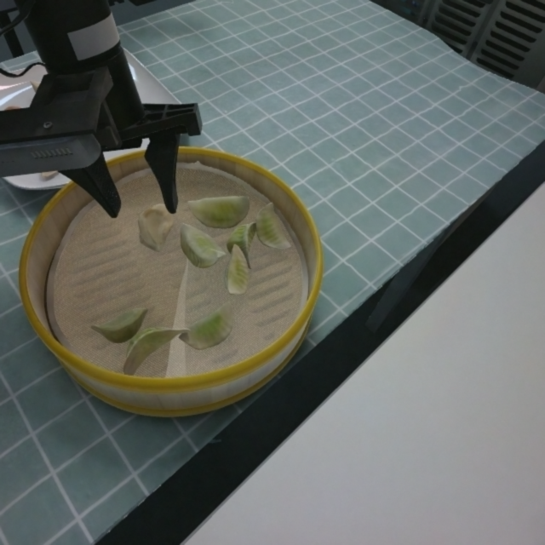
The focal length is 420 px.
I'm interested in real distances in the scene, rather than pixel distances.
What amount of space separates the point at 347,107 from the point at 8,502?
23.54 inches

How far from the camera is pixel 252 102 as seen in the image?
59.7cm

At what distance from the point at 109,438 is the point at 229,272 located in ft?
0.56

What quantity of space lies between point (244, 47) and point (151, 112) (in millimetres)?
418

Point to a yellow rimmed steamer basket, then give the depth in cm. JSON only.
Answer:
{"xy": [43, 246], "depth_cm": 37.8}

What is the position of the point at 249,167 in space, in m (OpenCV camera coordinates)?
(-0.023, -0.109, 0.435)

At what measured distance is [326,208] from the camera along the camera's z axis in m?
0.50

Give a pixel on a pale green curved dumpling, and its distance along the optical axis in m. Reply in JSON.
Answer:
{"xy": [222, 210], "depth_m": 0.427}

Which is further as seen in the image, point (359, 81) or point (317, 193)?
point (359, 81)

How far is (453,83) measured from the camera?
2.220 feet

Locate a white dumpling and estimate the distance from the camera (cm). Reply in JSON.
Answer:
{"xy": [153, 229], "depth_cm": 40.5}

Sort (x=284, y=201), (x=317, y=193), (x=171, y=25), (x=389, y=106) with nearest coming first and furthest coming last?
(x=284, y=201), (x=317, y=193), (x=389, y=106), (x=171, y=25)

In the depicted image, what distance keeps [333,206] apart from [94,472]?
363 mm

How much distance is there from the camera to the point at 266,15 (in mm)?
740

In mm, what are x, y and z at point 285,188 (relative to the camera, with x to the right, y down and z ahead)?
(13, -84, 418)

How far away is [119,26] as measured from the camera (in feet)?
2.23

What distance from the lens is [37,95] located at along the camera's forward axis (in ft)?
0.90

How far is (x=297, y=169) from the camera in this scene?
0.53 m

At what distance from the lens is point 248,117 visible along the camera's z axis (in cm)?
58.1
